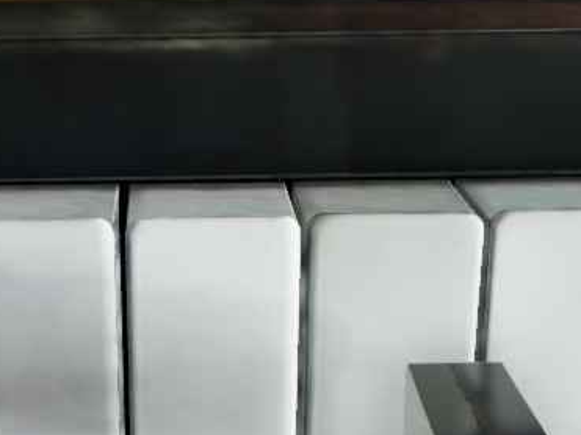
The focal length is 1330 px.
What's the straight distance from point [210, 393] over to the white key at [36, 426]? In metres, please. Leave out the unit.
0.024
What's the straight distance from point [530, 262] over to point [359, 343]? In metres, please. Leave out the unit.
0.024
What's the straight distance from point [245, 309] over to point [115, 191]? In metres, please. Leave out the unit.
0.027
What's the straight distance from point [241, 349] over to point [301, 188]? In metres, please. Leave out the unit.
0.027
In this picture, how far from the camera is point [359, 343]? In metres, please. Leave out the unit.
0.177
Camera distance of the white key at [36, 426]? In metres, please. Leave out the unit.
0.177
